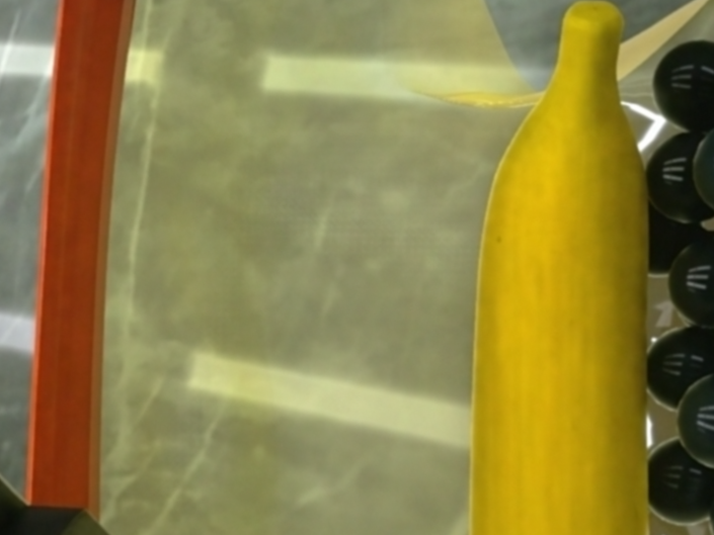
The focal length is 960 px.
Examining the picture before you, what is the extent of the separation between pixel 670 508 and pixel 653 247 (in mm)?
57

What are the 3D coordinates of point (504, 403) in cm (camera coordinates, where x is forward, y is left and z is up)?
(19.1, -3.0, -2.7)

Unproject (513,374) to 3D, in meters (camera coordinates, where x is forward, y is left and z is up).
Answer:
(0.191, -0.032, -0.022)

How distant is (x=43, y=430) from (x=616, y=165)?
0.384ft

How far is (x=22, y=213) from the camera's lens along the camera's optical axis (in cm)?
32.6

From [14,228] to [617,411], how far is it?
0.219m

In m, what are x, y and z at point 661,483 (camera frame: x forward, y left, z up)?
(0.198, -0.065, -0.046)

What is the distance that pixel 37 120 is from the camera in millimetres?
334

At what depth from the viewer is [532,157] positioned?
7.53 inches

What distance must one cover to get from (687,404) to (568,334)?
0.027m

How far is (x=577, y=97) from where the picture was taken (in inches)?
7.25

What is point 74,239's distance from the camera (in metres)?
0.149

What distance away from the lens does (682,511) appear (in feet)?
0.646

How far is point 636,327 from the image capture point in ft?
0.642

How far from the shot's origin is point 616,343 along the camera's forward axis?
191 mm

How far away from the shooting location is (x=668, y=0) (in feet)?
0.815

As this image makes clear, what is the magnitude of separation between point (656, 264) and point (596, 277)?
27 millimetres

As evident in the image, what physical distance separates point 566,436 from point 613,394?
0.014 meters
